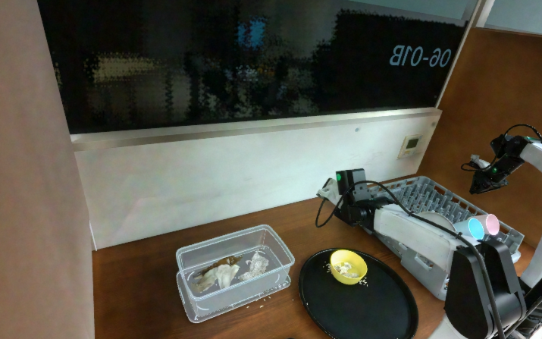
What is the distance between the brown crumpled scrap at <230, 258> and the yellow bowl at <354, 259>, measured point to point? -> I get 42.3 cm.
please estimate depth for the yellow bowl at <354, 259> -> The camera is 99.5 cm from the yellow bowl at <354, 259>.
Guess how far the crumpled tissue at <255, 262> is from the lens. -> That's 94.1 cm.
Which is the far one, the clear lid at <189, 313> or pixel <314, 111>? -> My answer is pixel <314, 111>.
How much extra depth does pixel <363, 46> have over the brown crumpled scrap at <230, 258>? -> Approximately 20.0 cm.
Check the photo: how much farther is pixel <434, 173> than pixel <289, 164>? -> About 41.2 cm further away.
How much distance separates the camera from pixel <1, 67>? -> It's about 30.8 cm away.
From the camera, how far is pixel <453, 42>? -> I'd estimate 135.1 cm.
